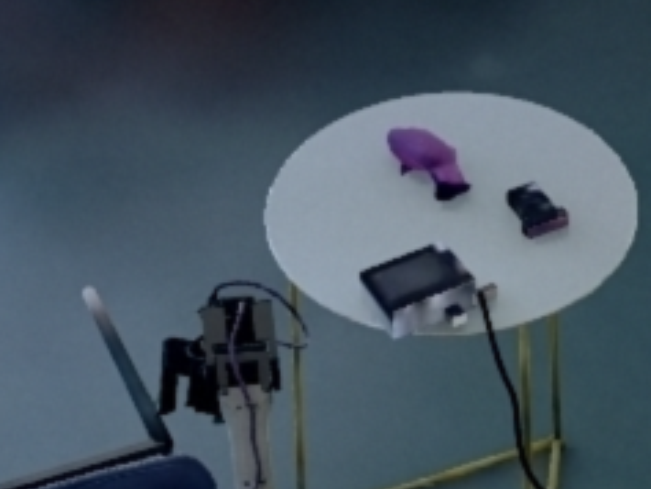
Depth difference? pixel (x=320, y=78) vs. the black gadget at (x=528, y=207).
~1.34m
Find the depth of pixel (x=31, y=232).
~5.64m
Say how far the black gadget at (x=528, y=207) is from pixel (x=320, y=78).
~1.39m
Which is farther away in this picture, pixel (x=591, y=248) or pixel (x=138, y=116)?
pixel (x=138, y=116)
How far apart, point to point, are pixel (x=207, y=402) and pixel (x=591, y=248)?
~0.57m
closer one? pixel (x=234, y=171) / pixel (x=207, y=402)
pixel (x=207, y=402)
